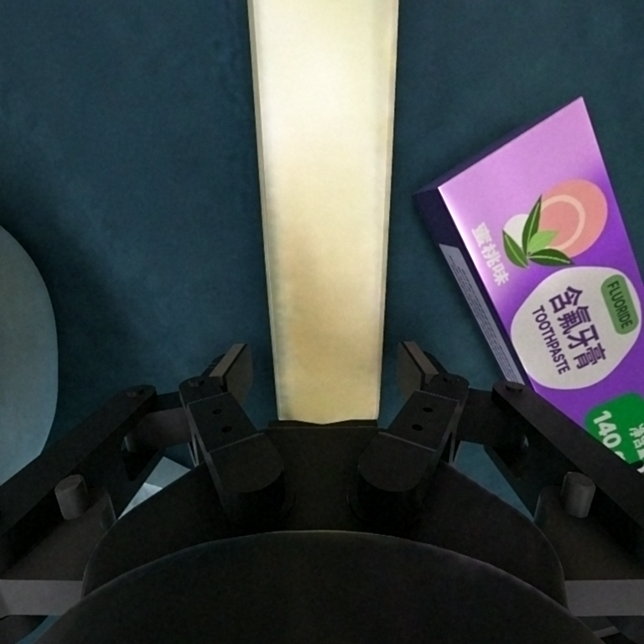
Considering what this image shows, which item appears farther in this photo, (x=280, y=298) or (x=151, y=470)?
(x=280, y=298)

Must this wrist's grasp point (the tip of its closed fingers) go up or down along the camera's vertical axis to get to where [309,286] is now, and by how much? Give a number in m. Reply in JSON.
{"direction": "up", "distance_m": 0.035}

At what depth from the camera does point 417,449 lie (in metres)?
0.064

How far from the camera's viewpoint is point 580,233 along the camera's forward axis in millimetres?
118

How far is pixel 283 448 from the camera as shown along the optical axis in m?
0.078

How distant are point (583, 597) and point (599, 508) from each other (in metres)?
0.017

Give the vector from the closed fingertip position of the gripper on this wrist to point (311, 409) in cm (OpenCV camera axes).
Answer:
(-0.6, 2.6, 0.5)

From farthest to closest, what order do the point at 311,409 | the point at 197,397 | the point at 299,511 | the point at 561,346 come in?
the point at 311,409 > the point at 561,346 > the point at 197,397 > the point at 299,511

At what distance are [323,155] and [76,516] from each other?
0.436ft

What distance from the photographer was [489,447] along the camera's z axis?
106 millimetres

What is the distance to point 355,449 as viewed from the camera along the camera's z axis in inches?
3.02

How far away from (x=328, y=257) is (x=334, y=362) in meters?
0.051

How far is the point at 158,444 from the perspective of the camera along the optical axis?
4.12 inches

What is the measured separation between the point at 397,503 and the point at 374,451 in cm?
1.1

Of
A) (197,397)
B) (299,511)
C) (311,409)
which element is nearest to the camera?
(299,511)

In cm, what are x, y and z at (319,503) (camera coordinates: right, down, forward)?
(0.0, 3.6, 6.2)

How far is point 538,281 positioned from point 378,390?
8.3 centimetres

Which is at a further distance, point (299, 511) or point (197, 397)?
point (197, 397)

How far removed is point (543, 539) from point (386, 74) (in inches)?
5.66

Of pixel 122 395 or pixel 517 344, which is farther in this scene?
pixel 517 344

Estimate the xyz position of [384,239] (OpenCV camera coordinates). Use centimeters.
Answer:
(2.7, -3.5, 13.4)

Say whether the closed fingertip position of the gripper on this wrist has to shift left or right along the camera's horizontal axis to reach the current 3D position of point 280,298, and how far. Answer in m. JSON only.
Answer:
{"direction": "left", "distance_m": 0.020}

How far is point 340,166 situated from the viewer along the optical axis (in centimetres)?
12.5

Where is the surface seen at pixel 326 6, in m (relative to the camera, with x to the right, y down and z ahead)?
(0.002, -0.110, 0.110)

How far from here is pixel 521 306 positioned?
12.8 cm

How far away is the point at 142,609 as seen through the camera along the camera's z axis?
2.5 centimetres

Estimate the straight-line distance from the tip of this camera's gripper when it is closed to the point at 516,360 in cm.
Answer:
8.7
